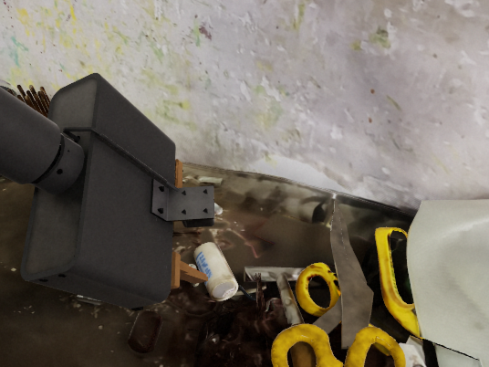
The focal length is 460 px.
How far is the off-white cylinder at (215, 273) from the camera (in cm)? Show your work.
True size ≈ 6.3 cm
Edge pixels: (201, 244), (228, 298)
Apparent size = sqrt((228 - 201)^2 + (298 - 244)^2) = 60 px
Depth = focal length * true size / apparent size = 460 * 6.3 / 60 = 48.3 cm
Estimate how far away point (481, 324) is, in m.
0.369
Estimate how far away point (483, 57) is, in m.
0.389
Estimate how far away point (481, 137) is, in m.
0.426
